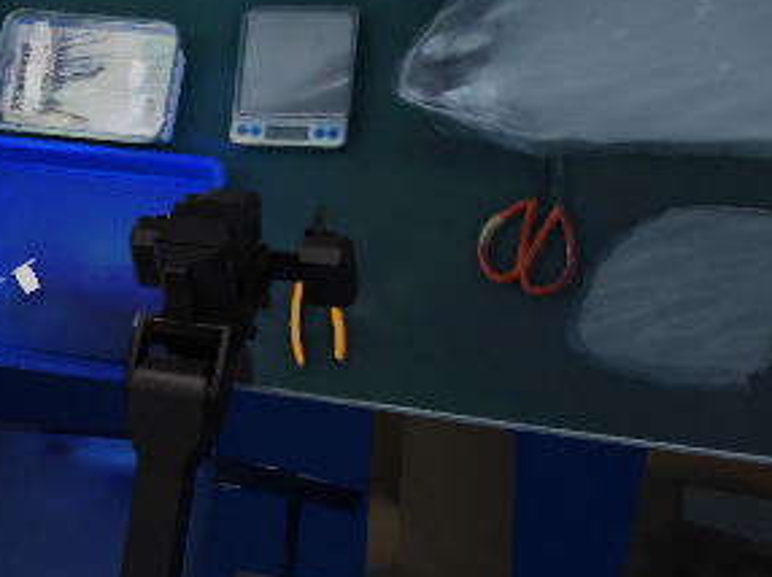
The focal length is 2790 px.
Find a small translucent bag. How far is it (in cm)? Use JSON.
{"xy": [686, 324], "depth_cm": 246.0}
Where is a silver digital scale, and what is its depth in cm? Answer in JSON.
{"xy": [292, 87], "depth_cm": 265.0}
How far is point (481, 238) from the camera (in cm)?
255.5
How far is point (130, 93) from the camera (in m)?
2.675
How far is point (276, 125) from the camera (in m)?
2.648
